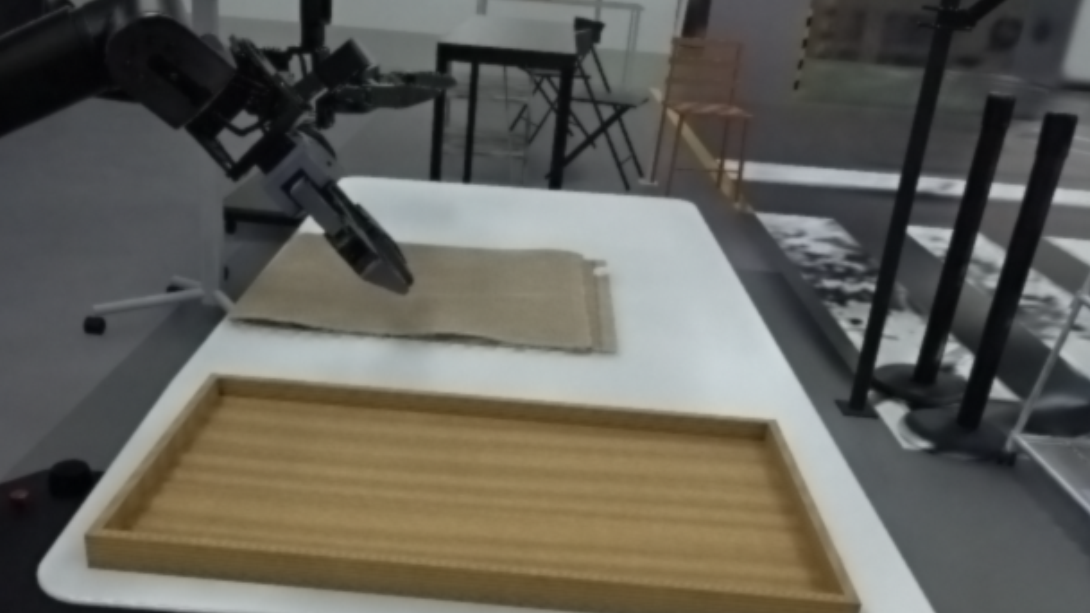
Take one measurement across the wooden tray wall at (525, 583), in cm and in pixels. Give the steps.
True span ≈ 47.2 cm
Endpoints: (84, 544), (845, 612)
Span in pixels = √((845 - 84)² + (612 - 544)²) = 764 px
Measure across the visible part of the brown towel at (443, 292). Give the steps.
True span ≈ 40.6 cm
Endpoints: (254, 279), (612, 304)
Span in pixels = √((612 - 254)² + (304 - 279)²) = 359 px
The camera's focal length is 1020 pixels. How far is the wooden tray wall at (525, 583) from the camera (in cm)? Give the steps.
Distance from the camera = focal length × true span / span in pixels = 1020 × 47.2 / 764 = 63.0 cm
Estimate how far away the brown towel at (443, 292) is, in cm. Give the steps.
Distance from the camera = focal length × true span / span in pixels = 1020 × 40.6 / 359 = 115.4 cm
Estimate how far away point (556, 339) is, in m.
1.046
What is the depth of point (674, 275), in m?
1.302
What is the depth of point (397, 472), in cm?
77.0
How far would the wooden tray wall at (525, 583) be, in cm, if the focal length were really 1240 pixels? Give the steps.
Distance from the camera = focal length × true span / span in pixels = 1240 × 47.2 / 764 = 76.6 cm
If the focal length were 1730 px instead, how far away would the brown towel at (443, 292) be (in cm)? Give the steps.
Distance from the camera = focal length × true span / span in pixels = 1730 × 40.6 / 359 = 195.6 cm
